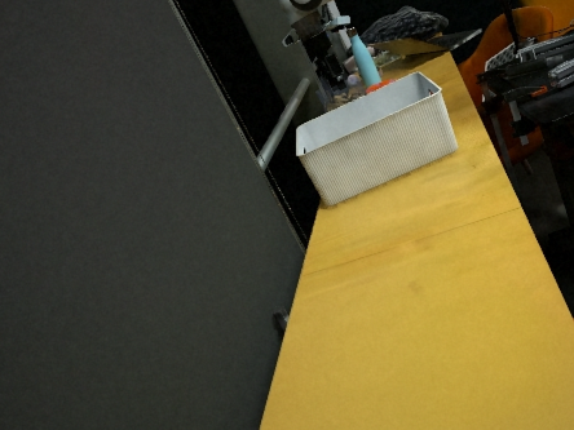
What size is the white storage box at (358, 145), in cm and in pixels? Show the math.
Real span ≈ 36.5 cm
Opposite edges: (305, 169), (445, 107)
Apparent span = sqrt((445 - 305)^2 + (169 - 107)^2) = 153 px
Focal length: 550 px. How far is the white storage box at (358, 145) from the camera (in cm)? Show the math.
Distance = focal length * real span / apparent span = 550 * 36.5 / 153 = 131.2 cm
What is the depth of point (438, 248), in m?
1.006
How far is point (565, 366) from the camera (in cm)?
65.9
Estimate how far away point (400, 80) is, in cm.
154.7
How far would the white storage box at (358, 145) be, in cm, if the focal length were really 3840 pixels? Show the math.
Distance = focal length * real span / apparent span = 3840 * 36.5 / 153 = 916.1 cm
